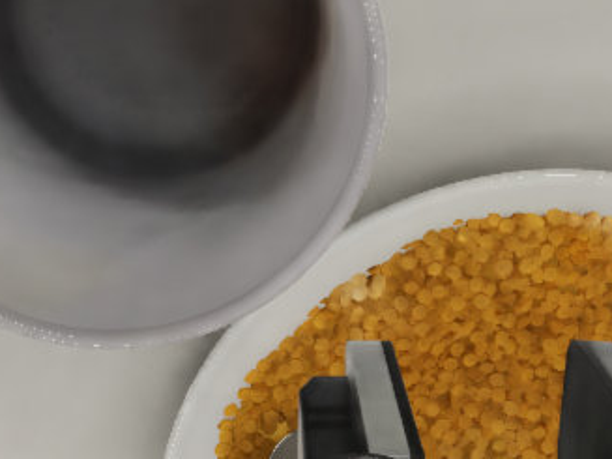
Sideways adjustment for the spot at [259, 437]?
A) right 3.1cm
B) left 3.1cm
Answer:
B
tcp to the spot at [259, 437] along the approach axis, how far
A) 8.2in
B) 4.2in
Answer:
B
